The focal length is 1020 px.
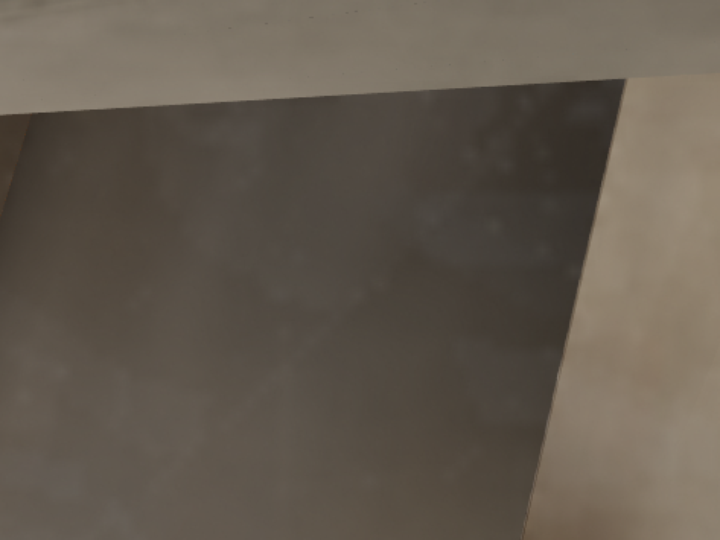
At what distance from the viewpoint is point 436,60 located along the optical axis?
0.077 metres

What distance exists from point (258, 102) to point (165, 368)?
0.166 meters

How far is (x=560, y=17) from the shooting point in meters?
0.067

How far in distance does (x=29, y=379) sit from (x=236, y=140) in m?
0.206

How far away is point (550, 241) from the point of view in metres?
0.475

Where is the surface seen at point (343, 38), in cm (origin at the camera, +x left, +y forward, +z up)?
(0.1, 7.7, 1.7)

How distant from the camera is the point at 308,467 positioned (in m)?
0.506

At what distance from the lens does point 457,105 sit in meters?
0.532

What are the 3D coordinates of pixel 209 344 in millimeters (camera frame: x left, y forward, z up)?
(85, 572, -43)

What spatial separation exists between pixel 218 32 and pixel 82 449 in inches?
21.96

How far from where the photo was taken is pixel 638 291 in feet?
0.383

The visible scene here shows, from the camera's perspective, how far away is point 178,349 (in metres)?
0.585

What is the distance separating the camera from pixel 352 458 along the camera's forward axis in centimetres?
49.3

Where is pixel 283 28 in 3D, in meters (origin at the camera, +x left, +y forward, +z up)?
(0.006, 0.078, 0.018)

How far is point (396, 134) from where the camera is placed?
1.797 feet
